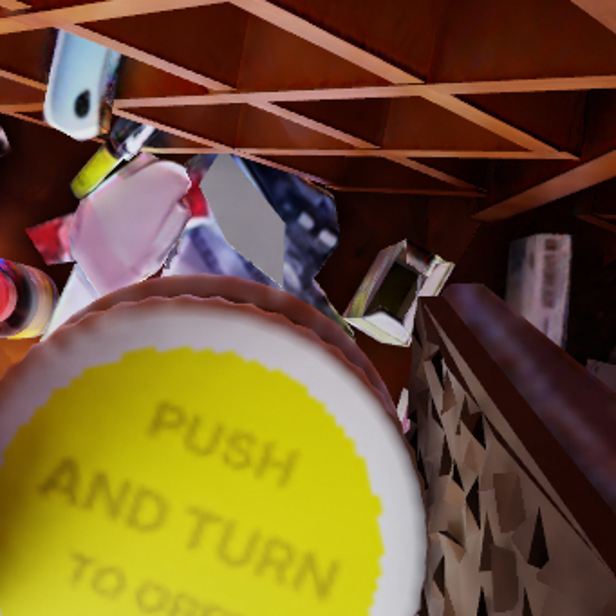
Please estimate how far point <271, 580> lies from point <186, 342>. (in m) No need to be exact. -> Straight line: 0.02 m.
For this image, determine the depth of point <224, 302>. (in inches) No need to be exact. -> Roughly 3 in.
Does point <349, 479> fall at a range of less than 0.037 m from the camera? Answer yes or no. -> no
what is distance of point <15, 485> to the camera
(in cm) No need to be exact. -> Around 7 cm.
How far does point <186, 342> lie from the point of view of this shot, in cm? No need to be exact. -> The depth is 7 cm.
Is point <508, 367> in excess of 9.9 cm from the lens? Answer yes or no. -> no
